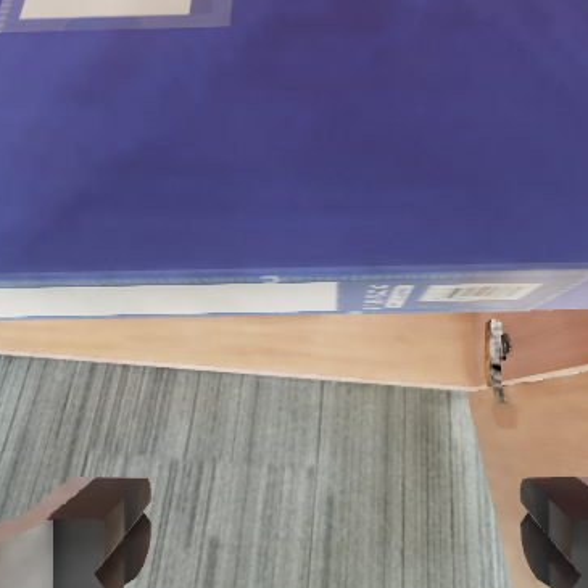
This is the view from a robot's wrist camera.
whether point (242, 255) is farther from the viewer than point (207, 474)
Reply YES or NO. NO
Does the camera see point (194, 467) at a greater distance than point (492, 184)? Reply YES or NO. YES
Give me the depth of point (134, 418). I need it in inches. 25in or so.
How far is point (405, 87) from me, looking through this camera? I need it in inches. 4in.
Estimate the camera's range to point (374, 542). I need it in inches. 22in or so.
